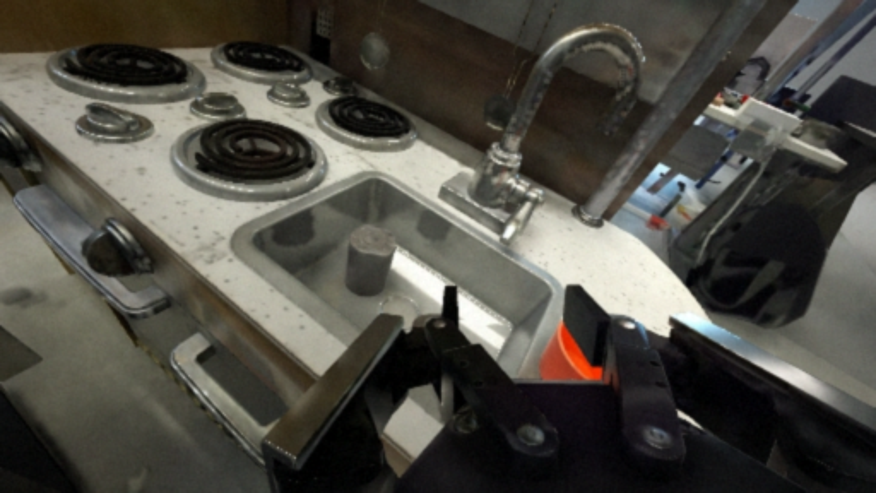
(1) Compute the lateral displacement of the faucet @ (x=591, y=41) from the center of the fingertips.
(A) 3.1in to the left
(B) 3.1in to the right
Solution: B
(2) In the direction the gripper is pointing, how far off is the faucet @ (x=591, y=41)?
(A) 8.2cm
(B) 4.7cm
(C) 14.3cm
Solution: C
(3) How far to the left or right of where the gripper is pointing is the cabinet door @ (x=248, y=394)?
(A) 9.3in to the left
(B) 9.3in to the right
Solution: A
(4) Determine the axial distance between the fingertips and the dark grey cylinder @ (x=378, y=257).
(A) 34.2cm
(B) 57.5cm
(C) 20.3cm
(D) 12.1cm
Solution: D
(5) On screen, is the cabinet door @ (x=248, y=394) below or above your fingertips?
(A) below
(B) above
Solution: A
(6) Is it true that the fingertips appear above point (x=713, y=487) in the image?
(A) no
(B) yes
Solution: B
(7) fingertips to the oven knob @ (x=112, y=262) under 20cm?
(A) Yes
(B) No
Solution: B
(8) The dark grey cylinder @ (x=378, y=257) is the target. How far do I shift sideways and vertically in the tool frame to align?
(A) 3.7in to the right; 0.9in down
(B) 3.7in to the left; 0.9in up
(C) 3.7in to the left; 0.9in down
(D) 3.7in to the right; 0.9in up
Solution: C
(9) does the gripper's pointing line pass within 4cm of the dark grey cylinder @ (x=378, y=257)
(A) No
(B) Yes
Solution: A
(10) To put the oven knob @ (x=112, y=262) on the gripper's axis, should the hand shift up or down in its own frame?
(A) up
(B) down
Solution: B
